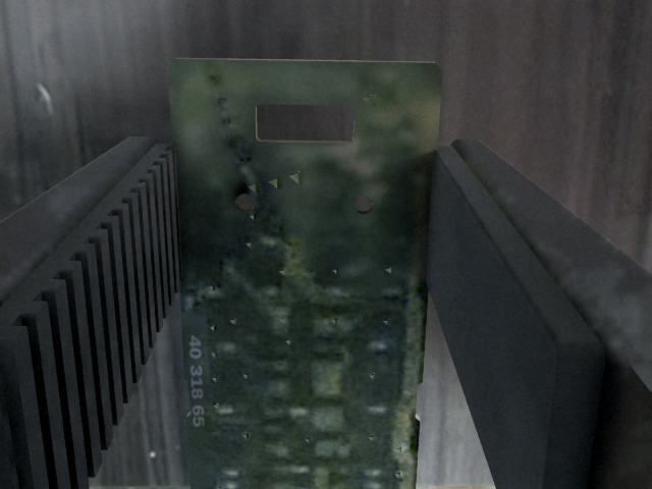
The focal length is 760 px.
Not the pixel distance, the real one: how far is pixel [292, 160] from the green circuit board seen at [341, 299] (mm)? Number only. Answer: 22
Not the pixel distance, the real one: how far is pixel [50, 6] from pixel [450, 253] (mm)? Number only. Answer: 179
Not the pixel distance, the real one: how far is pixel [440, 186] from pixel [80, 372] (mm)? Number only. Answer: 53
